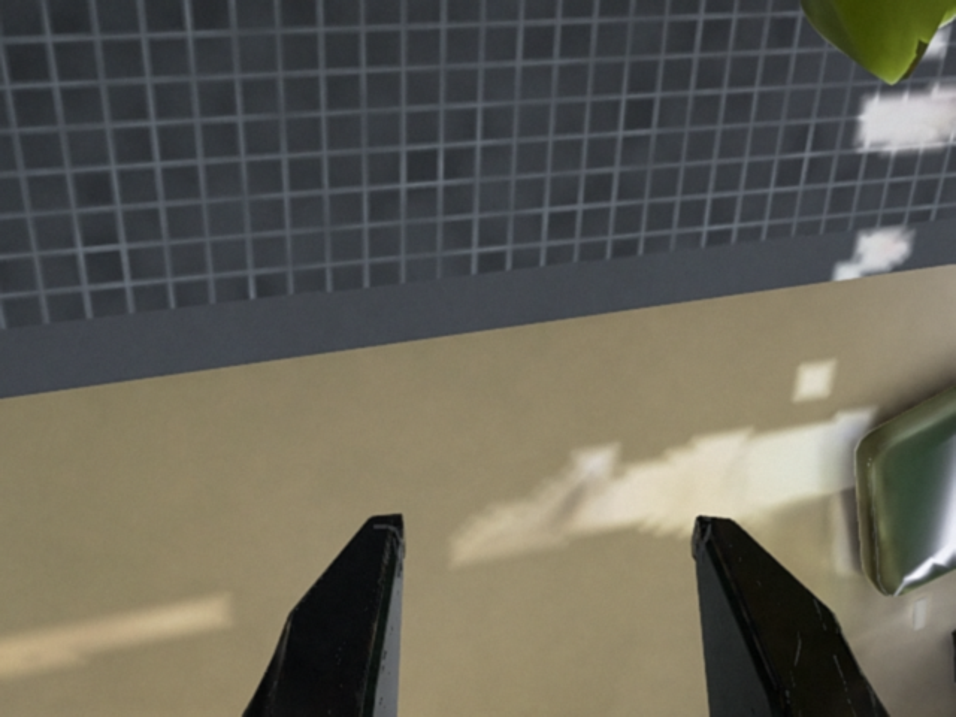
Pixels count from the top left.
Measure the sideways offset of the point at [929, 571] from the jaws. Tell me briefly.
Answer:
15.7 centimetres right to line up with the point at [929, 571].
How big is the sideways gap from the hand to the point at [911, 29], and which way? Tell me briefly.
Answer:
7.1 centimetres right, more or less.
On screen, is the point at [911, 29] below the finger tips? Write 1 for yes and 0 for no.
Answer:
0.
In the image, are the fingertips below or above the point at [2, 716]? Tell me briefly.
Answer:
In the image, the fingertips are above the point at [2, 716].
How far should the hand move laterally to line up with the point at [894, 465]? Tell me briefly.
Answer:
Probably 13.2 centimetres right.
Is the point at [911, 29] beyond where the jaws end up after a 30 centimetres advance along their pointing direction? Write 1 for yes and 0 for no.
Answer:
0
